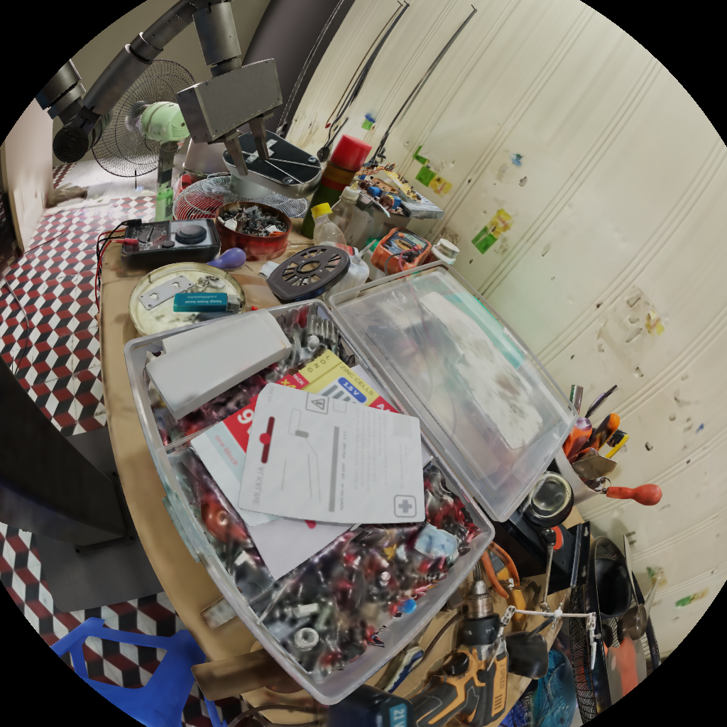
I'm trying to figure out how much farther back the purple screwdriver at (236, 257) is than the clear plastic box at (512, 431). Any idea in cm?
The depth of the purple screwdriver at (236, 257) minus the depth of the clear plastic box at (512, 431) comes out to 16.7 cm.
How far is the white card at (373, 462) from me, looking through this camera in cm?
The distance from the camera to the white card at (373, 462) is 17.5 cm.
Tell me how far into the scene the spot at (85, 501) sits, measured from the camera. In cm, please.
The distance from the camera to the spot at (85, 501) comes out to 31.5 cm.
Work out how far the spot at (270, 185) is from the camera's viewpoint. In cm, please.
The camera sees the spot at (270, 185) at a depth of 47.3 cm.
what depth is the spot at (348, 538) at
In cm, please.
The image puts the spot at (348, 538) at a depth of 14.1 cm.
